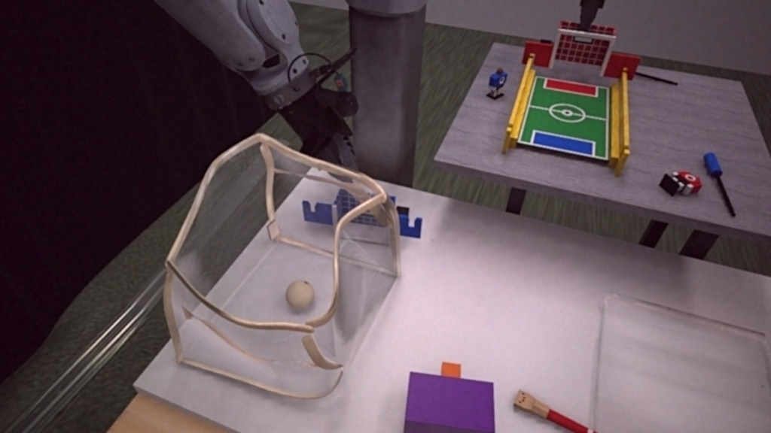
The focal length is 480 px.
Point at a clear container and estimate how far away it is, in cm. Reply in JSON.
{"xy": [248, 183], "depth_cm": 65.1}
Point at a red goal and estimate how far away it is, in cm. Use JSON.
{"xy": [602, 43], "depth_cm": 83.2}
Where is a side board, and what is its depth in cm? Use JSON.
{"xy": [522, 102], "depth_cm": 77.0}
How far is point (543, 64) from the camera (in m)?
0.847
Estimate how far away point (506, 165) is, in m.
0.675
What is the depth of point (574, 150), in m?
0.686
